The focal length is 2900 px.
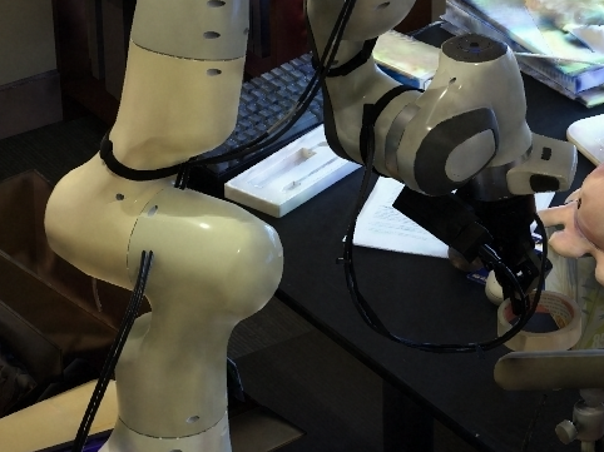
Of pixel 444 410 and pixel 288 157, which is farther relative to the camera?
pixel 288 157

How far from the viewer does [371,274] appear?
11.493ft

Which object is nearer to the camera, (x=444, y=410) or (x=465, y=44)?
(x=465, y=44)

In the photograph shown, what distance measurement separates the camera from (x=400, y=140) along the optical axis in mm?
3034

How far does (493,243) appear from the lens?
3.193 metres

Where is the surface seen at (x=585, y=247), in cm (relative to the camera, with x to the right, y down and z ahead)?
(32.0, 2.4, 326.9)

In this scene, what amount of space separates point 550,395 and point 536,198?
43.7cm

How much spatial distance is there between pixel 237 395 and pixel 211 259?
155.3cm

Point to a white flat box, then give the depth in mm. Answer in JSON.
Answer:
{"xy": [275, 183], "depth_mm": 3670}

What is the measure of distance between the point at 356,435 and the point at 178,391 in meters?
1.701

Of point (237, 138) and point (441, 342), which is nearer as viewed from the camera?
point (441, 342)

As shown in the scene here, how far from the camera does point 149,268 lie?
270.4 centimetres

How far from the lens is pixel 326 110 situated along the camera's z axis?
10.080 ft

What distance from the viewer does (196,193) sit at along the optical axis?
108.74 inches

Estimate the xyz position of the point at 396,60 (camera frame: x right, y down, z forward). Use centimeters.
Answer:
(12.8, -22.4, 392.1)

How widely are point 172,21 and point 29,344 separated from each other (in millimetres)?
1648

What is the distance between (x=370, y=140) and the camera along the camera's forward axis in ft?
9.916

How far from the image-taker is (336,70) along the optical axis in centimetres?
301.5
